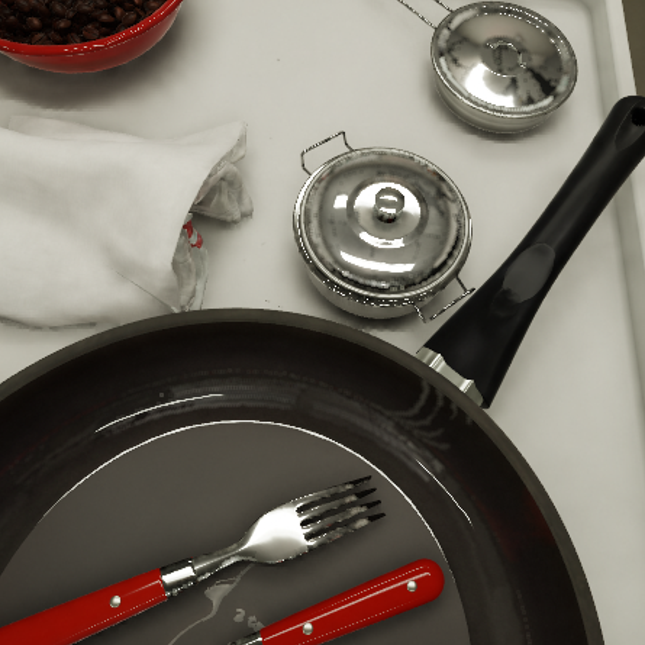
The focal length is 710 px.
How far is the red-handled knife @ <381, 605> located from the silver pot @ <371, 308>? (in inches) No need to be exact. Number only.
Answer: 6
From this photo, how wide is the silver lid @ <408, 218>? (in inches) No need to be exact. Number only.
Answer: 4
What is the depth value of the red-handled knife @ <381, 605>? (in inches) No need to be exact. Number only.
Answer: 13
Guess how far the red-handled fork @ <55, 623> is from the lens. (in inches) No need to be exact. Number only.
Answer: 12
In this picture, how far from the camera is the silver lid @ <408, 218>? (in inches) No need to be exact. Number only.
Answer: 15
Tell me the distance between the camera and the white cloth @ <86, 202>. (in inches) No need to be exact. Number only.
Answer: 14
